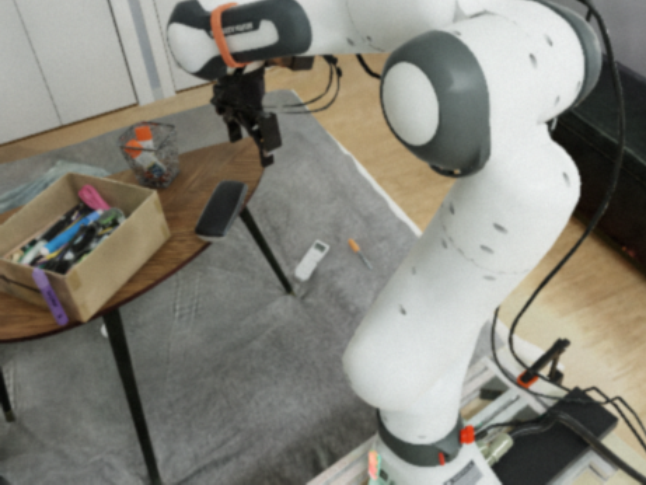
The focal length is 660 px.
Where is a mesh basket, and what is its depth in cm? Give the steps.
Position in the image: (168, 181)
Edges: (146, 120), (150, 186)
Apparent span = √((150 - 146)² + (186 - 120)²) = 66 px
Physical span ≈ 13.5 cm
Depth = focal length · physical span / apparent span = 660 · 13.5 / 66 = 135.0 cm
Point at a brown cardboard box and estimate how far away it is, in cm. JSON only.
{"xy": [80, 304], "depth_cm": 106.4}
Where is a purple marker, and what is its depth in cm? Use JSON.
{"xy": [59, 314], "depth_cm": 106.7}
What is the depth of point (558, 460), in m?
1.010
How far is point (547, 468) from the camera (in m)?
1.001
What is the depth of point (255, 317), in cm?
172.2
